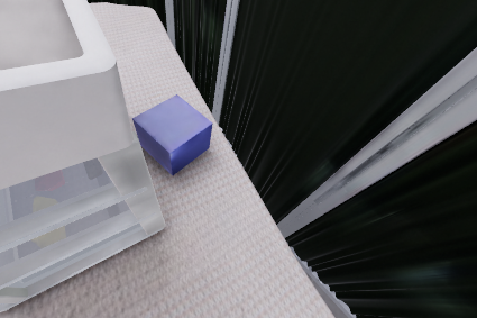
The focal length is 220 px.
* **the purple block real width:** 9 cm.
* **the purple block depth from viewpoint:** 28 cm.
